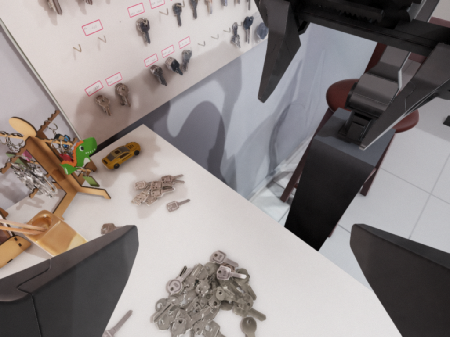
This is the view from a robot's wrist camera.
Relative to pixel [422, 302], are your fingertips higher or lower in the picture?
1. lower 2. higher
2. higher
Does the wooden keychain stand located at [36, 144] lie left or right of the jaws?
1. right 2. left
2. left
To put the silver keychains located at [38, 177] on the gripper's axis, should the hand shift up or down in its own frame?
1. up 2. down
2. down
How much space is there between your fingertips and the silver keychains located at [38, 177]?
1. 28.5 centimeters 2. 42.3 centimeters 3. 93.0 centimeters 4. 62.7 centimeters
2. 42.3 centimeters
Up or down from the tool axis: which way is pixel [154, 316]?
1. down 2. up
1. down
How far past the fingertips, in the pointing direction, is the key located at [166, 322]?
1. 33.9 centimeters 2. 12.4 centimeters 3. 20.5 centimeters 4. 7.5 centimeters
3. 20.5 centimeters
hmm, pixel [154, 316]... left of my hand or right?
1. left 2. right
1. left
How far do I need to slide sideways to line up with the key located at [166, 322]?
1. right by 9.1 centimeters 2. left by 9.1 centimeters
2. left by 9.1 centimeters
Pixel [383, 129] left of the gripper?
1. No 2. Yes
1. No
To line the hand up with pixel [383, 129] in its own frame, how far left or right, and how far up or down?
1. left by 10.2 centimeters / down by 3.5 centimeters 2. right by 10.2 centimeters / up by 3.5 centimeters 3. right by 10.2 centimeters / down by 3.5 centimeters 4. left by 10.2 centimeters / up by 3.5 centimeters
2. right by 10.2 centimeters / up by 3.5 centimeters
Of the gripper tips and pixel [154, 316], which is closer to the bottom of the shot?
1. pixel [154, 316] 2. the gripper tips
1. pixel [154, 316]
